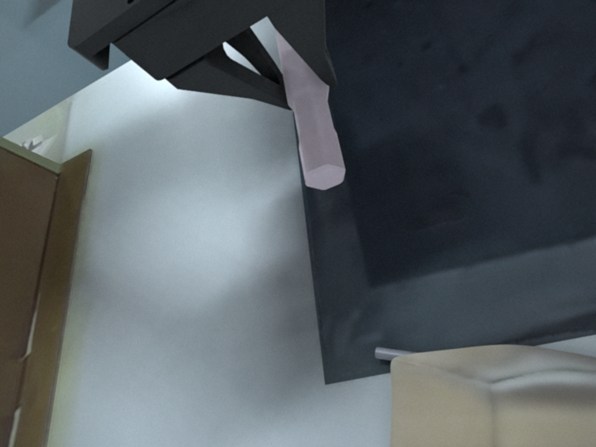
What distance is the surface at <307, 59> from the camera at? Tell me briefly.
About 18.7 centimetres from the camera.
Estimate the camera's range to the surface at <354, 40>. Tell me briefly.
The surface at <354, 40> sits about 30.9 centimetres away.
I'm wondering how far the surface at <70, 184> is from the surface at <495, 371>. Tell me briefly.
I get 38.6 centimetres.
